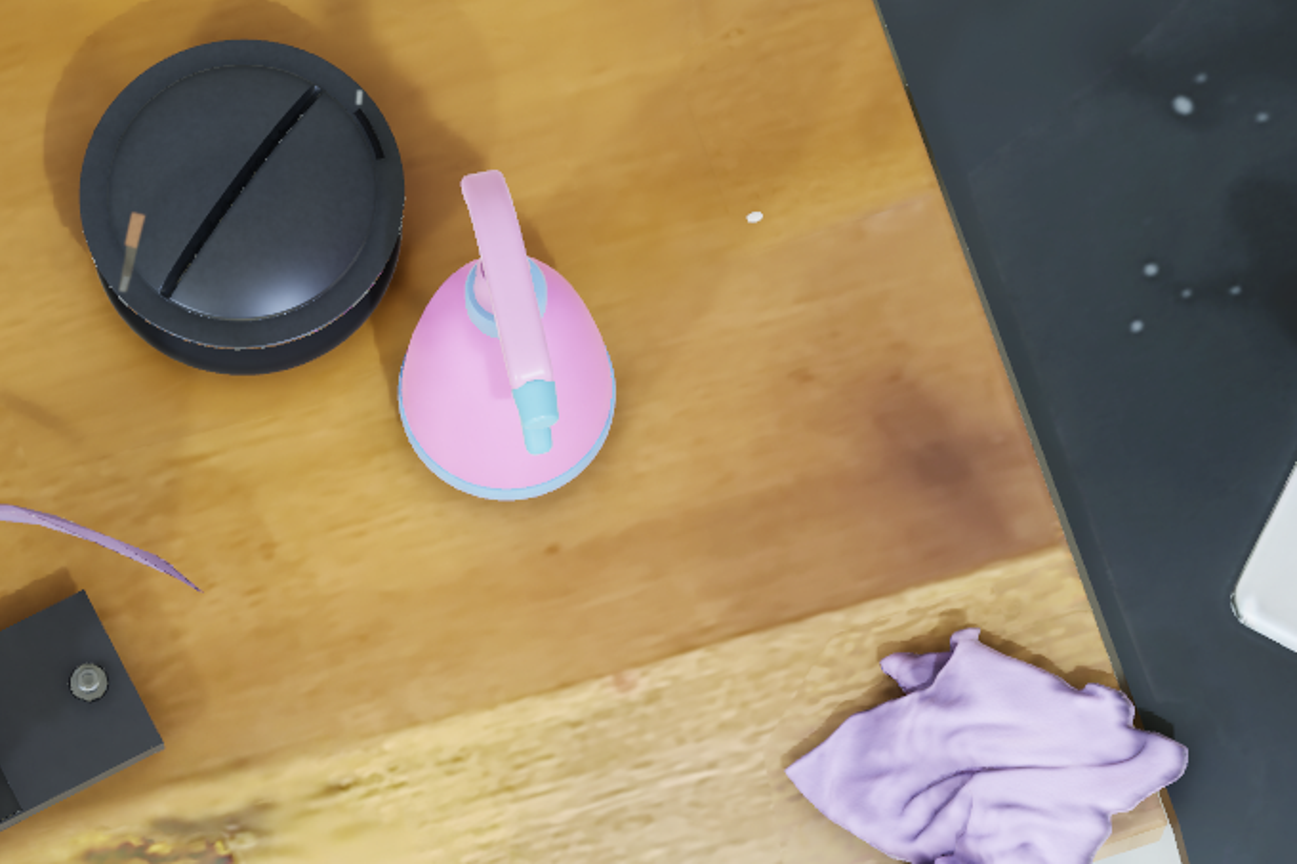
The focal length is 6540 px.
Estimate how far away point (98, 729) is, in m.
2.684
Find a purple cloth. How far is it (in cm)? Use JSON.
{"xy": [1042, 781], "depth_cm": 265.2}
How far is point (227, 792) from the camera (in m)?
2.699
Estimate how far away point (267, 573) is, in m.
2.727
